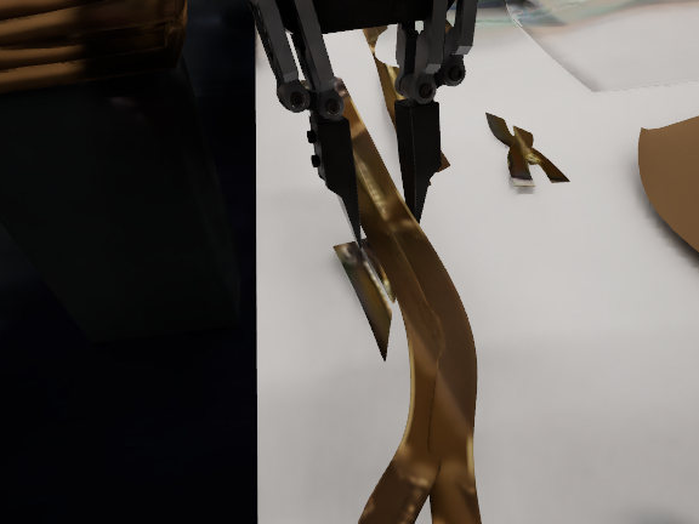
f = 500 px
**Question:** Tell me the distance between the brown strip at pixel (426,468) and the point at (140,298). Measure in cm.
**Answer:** 101.1 centimetres.

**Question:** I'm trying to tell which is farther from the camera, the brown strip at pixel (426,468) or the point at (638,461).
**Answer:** The point at (638,461).

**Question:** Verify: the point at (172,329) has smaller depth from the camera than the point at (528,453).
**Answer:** No.

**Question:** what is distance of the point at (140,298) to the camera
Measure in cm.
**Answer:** 104.1 centimetres.

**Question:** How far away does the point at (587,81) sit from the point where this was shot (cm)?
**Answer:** 41.7 centimetres.

